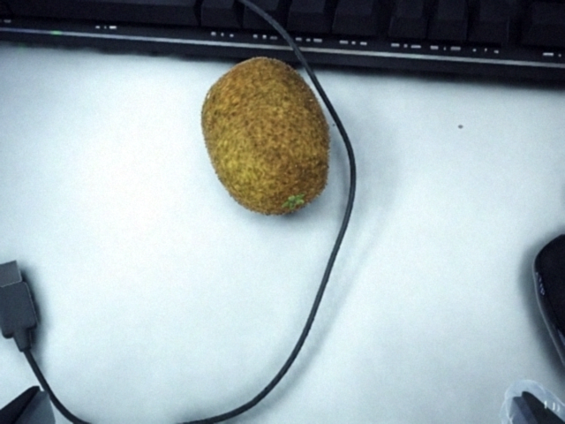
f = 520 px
the kiwi width, estimated: 53mm
the kiwi depth from viewpoint: 210mm
distance the kiwi at (243, 140) to the thin dark grey cable at (234, 412): 109mm
